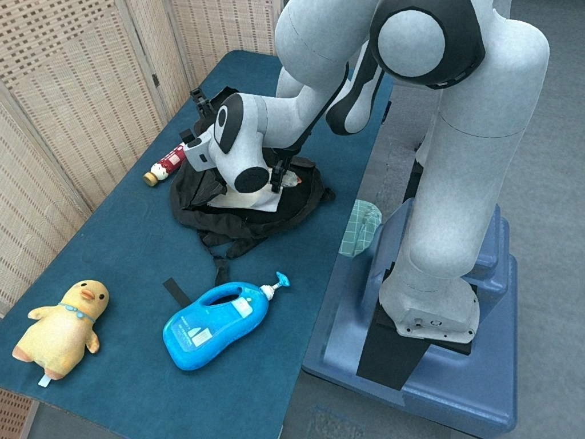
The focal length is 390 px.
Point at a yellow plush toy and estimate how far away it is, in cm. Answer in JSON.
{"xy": [53, 334], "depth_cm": 80.3}
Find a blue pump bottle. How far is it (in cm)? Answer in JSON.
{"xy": [191, 350], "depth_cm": 81.4}
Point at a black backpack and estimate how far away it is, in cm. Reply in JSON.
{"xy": [297, 203], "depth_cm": 110.9}
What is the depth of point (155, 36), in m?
1.41
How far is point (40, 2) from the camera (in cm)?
97.0
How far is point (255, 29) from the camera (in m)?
1.58
